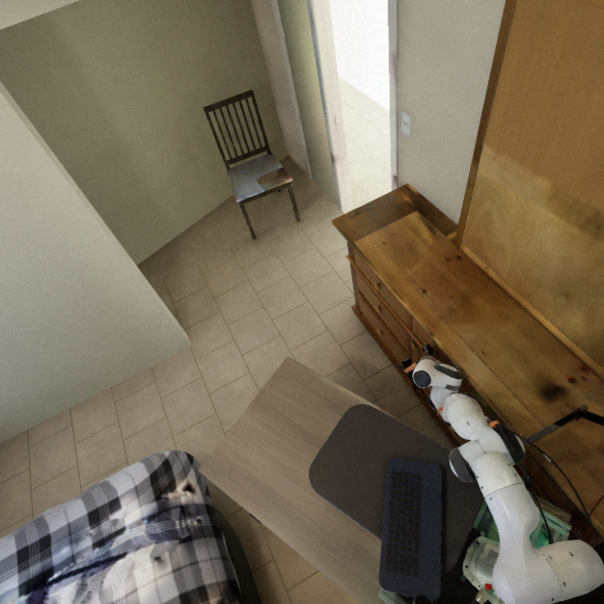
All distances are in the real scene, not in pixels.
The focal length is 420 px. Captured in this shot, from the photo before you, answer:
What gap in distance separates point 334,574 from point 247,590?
0.731m

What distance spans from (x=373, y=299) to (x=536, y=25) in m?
1.441

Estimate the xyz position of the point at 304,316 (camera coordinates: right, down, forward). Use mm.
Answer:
(16, 107, 2989)

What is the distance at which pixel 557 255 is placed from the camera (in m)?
1.484

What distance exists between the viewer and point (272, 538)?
7.132 feet

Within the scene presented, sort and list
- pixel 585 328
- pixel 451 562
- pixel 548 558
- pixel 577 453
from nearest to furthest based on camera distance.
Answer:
pixel 548 558 → pixel 451 562 → pixel 577 453 → pixel 585 328

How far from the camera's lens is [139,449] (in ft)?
8.569

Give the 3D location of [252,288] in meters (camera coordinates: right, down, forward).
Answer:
(-0.383, -0.107, 3.246)

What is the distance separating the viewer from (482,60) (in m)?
1.489

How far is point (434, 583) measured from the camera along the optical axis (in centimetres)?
117.7

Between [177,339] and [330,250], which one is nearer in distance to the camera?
[177,339]

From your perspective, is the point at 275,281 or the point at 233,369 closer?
the point at 233,369

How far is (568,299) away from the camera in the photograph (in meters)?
1.517

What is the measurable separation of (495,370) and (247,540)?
1.530 metres

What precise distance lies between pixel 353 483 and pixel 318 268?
6.674 feet

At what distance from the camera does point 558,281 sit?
1.528 m

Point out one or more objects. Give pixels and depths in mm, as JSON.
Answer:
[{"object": "chair", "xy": [275, 183], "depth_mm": 3252}, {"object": "dark tub", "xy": [370, 431], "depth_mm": 1489}, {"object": "drawer", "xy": [368, 293], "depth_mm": 2449}, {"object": "keyboard", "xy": [411, 550], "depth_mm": 1232}]

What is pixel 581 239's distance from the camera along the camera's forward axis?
4.488 ft
